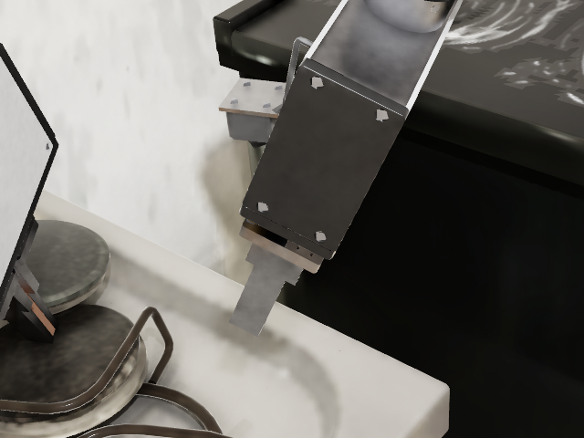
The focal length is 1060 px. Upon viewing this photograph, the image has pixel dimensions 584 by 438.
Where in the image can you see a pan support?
(176, 395)

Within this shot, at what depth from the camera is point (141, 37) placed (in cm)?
107.3

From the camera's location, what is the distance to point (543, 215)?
694mm

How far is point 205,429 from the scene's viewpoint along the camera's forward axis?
593mm

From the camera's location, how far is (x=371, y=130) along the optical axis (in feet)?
1.291

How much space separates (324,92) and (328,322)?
0.537m

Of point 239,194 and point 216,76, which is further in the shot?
point 239,194

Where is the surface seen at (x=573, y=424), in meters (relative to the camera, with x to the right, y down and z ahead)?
(0.207, 0.151, 0.778)

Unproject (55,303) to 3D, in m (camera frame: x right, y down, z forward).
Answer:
(-0.141, 0.050, 0.630)

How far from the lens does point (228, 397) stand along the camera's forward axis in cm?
61.1

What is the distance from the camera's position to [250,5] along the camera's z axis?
79.8cm

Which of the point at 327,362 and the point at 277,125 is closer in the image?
the point at 277,125

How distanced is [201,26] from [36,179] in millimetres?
624

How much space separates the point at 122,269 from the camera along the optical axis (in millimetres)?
694

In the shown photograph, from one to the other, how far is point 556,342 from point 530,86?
0.186 metres

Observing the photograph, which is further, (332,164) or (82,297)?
(82,297)

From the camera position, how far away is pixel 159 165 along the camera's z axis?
1160mm

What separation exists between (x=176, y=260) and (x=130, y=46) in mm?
440
